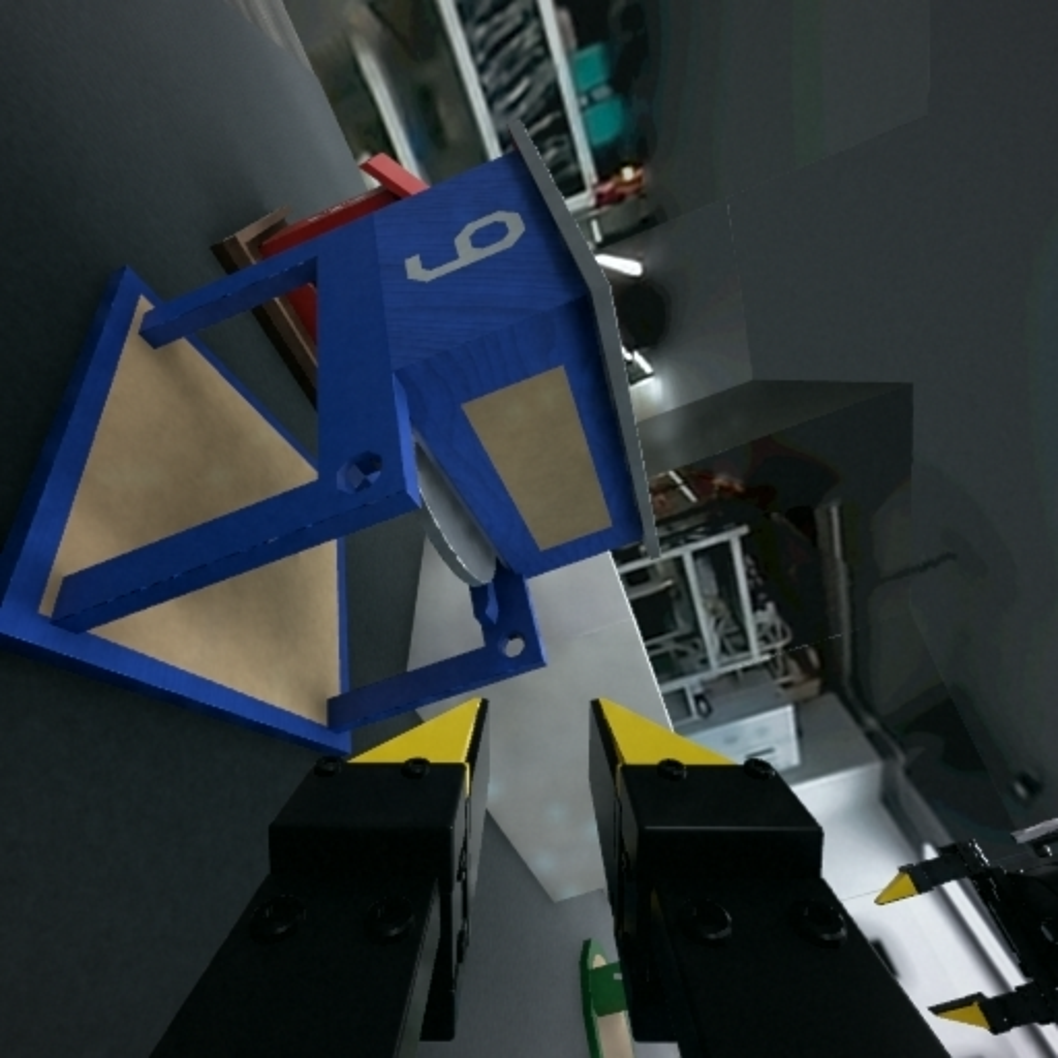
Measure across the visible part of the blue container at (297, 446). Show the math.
Real size ≈ 18.0 cm
Edge pixels: (233, 273), (397, 714)
Apparent size = √((397 − 233)² + (714 − 273)²) = 471 px
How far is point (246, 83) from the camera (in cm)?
44.7
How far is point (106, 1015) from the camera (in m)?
0.128
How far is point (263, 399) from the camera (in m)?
0.297
